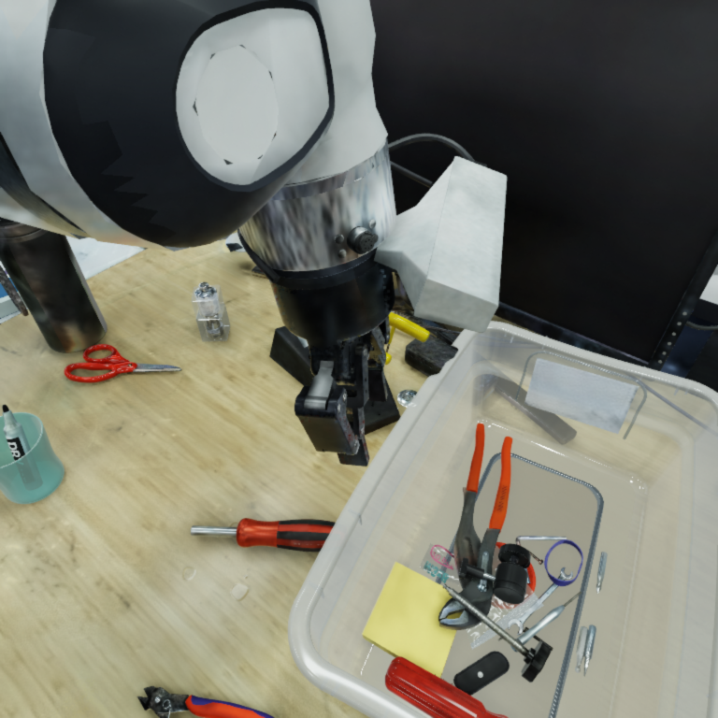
- In three-dimensional space, how far apart are the red-black screwdriver at x=271, y=531 and the black water bottle at x=62, y=324?
- 44.1 centimeters
- What's the camera depth reading for the red-black screwdriver at x=271, y=531?
- 52.4 centimeters
- Find the depth of the black water bottle at x=62, y=324.
- 72.3 centimeters
